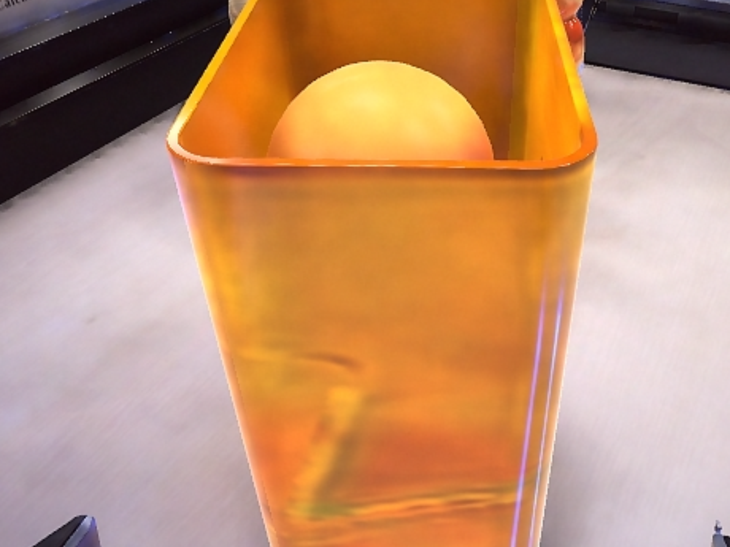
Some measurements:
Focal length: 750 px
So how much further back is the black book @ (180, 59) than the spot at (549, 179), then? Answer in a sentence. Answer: The depth of the black book @ (180, 59) exceeds that of the spot at (549, 179) by 0.270 meters.
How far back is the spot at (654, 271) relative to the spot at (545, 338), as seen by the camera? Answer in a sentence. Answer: Relative to the spot at (545, 338), the spot at (654, 271) is further back by 0.139 meters.
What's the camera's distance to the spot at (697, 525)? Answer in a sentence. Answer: In this image, the depth of the spot at (697, 525) is roughly 0.177 meters.
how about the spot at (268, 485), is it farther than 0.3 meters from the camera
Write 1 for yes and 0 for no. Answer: 0
